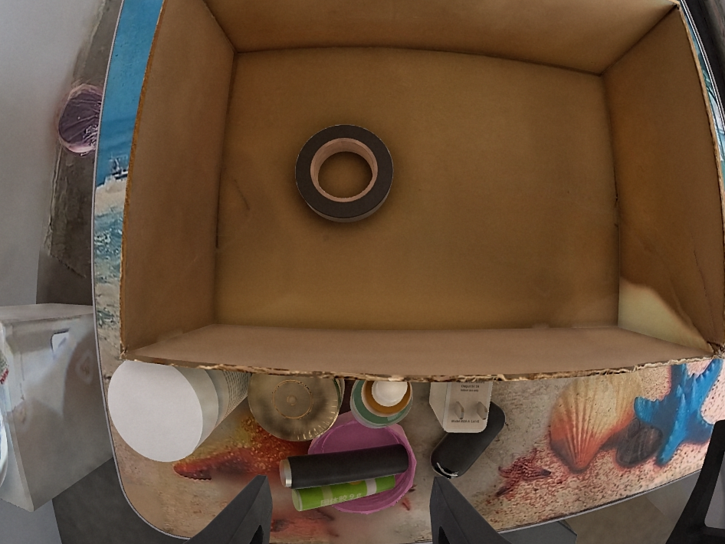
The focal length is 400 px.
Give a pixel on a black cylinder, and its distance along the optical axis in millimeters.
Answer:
(369,464), 224 millimeters

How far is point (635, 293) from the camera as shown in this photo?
0.231 m

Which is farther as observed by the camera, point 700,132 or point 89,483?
point 89,483

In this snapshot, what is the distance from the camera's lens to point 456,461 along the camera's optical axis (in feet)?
0.793

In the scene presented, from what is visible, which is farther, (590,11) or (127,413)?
(590,11)

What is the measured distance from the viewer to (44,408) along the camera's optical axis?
17.40 inches

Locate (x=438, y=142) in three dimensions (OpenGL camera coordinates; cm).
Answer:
(5.0, 8.5, -25.4)

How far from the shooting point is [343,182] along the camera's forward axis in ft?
0.831

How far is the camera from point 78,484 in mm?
701

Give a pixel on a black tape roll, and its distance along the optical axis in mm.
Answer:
[327,209], 234 mm

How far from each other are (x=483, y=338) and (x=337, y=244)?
106 millimetres

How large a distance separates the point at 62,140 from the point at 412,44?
29.78 inches

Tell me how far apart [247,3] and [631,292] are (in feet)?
1.024

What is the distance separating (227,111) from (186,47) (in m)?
0.075

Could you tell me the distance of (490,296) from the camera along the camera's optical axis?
0.826 ft

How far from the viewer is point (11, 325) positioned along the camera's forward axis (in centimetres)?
39.1

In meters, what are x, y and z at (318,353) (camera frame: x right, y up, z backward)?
(-0.020, -0.037, -0.180)

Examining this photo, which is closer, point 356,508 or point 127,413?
point 127,413

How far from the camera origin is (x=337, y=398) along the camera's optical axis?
214 millimetres
